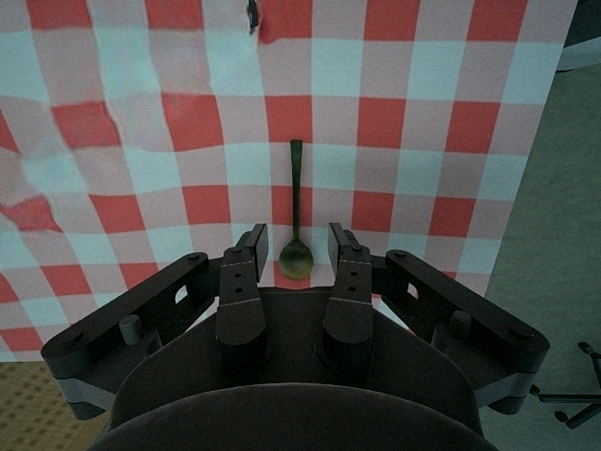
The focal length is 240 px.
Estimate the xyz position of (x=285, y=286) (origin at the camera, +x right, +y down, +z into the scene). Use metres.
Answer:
(-0.016, 0.067, 0.262)

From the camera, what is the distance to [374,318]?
0.235 ft

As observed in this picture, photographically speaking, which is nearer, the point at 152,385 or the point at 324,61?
the point at 152,385

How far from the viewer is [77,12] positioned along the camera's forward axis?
17.3 centimetres

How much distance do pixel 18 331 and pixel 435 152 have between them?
509mm

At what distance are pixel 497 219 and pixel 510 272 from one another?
3.905 ft

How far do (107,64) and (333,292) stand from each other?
0.24 metres

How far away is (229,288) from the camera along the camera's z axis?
0.08 meters

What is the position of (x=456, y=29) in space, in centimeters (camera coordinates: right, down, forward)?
(11.7, -14.6, 17.6)

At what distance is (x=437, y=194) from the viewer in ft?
0.73

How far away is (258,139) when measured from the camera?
0.20 meters

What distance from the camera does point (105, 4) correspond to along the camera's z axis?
17.1 centimetres

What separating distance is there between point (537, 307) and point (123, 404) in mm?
1699

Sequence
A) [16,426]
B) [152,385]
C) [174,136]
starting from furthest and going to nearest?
[16,426] → [174,136] → [152,385]

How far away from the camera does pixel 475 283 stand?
26.1cm

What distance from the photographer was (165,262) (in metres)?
0.25

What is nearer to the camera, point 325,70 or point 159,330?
point 159,330

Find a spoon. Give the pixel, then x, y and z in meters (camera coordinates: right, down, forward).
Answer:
[299,256], at (-0.001, 0.033, 0.246)
